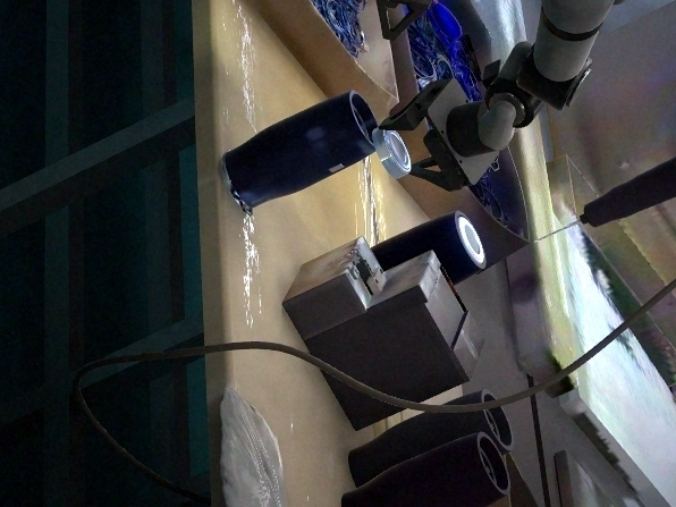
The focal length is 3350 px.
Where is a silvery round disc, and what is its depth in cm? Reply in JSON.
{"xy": [391, 145], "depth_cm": 363.3}
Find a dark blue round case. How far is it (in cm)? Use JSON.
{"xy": [346, 125], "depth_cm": 367.3}
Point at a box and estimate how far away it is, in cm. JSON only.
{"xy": [354, 314], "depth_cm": 371.5}
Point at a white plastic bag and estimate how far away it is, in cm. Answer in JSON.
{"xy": [247, 470], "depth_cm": 339.3}
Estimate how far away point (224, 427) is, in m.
3.417
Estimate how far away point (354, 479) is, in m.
3.693
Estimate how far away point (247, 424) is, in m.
3.442
